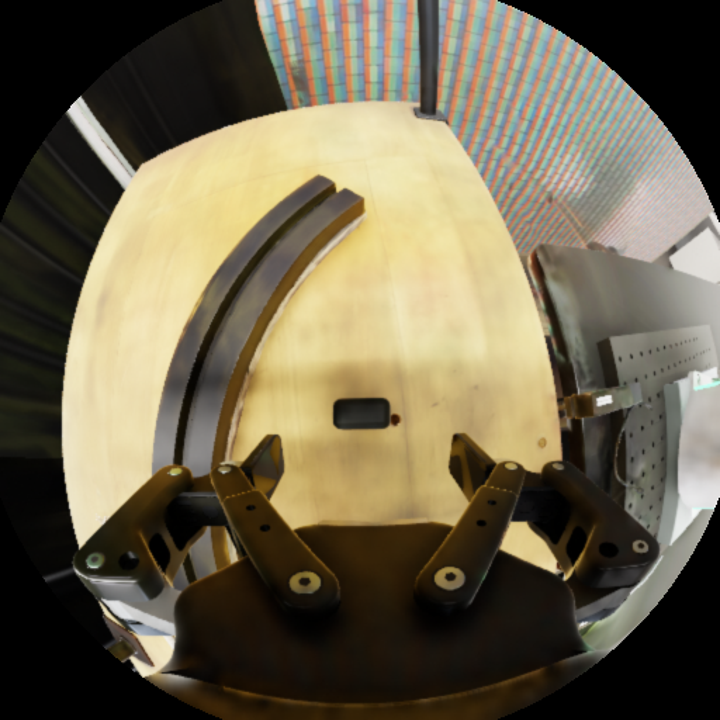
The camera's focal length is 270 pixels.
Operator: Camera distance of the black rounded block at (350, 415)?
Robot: Approx. 12.4 cm.
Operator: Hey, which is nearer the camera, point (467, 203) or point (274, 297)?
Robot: Point (274, 297).
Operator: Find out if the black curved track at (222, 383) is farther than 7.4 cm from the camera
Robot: Yes.
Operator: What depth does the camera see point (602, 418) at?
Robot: Approx. 17.5 cm.
